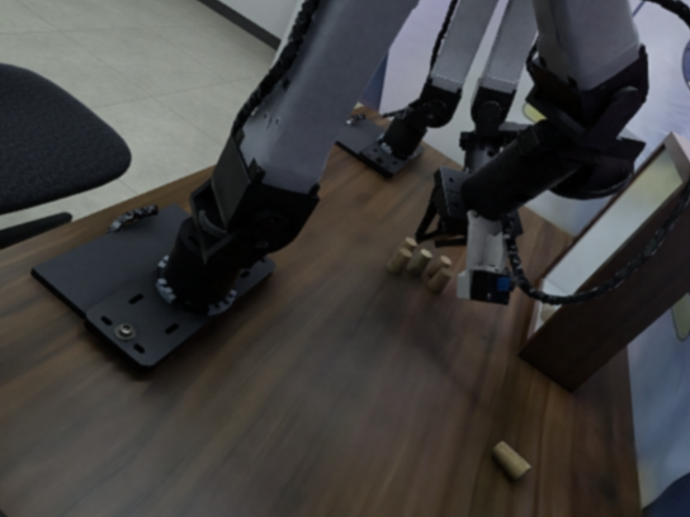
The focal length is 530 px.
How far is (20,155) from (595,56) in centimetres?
89.6

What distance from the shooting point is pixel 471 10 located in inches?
31.75

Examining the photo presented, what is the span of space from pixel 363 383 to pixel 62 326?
269 millimetres

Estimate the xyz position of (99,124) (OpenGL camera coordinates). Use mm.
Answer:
(-522, 284, -1079)

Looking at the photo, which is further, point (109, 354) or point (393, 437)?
point (393, 437)

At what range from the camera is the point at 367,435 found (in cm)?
46.8

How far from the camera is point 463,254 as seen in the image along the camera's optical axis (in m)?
0.813

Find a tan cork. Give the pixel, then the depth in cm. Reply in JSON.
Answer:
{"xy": [504, 451], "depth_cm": 51.2}

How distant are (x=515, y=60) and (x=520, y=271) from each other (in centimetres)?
44.5

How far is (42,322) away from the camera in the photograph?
0.395 m

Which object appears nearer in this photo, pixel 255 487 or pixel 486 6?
pixel 255 487

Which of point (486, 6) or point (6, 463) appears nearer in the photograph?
point (6, 463)

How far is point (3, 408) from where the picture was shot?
0.336m

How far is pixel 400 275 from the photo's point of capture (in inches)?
26.99

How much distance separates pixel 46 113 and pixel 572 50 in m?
0.995

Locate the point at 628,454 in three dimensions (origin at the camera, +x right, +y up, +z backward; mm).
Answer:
(307, -213, -626)

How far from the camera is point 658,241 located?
0.467 metres

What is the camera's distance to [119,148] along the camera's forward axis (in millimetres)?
1056
